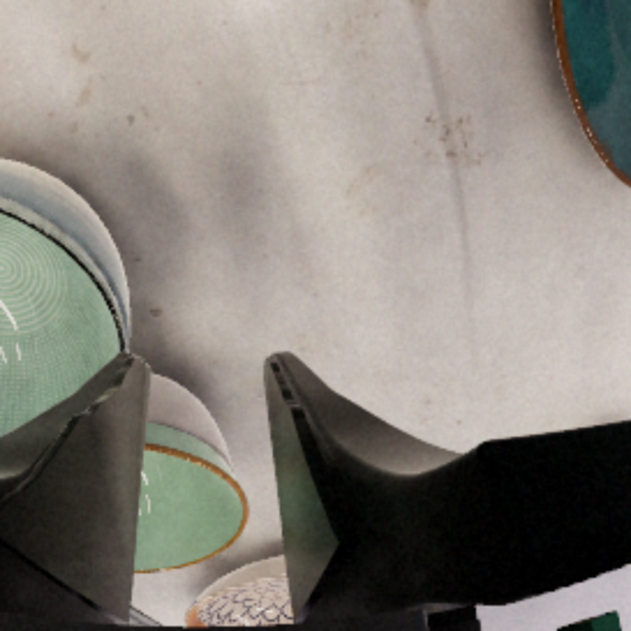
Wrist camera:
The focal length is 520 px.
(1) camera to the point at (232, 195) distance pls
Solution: ~8.3 inches
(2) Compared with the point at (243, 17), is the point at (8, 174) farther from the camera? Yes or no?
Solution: no
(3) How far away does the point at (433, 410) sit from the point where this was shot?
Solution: ~13.2 inches
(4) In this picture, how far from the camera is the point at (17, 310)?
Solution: ~7.7 inches
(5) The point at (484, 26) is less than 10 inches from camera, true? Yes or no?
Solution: yes
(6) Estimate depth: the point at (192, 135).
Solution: ~7.5 inches
